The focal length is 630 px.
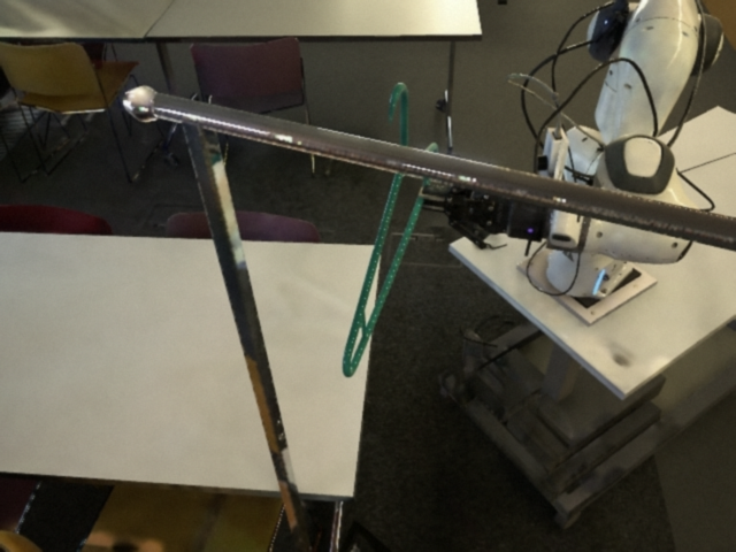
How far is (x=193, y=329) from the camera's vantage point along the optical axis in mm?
1574

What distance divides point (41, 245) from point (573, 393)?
1.677 m

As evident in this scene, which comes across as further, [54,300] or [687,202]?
[54,300]

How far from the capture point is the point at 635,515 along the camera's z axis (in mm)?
1951

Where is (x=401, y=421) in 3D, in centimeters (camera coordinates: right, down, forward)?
(11.9, 51.1, 221.9)

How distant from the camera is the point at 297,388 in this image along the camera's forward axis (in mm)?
1437

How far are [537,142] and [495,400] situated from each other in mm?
1368

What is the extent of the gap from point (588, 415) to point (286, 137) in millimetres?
1660

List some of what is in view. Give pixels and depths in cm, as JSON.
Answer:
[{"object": "green coat hanger", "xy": [361, 346], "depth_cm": 68.5}, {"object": "clothes rack", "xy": [199, 140], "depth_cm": 65.4}]

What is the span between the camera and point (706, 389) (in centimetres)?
207.1

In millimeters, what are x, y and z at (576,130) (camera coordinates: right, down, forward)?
(462, -322, 1399)

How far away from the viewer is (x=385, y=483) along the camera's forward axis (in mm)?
2053

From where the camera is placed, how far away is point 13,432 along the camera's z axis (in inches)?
54.17

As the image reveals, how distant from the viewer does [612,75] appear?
1220mm

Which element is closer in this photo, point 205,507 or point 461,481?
point 205,507

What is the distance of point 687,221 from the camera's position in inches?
19.30

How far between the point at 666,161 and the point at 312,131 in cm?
48.2

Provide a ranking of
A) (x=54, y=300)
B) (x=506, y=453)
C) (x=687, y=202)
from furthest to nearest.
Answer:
(x=506, y=453)
(x=54, y=300)
(x=687, y=202)
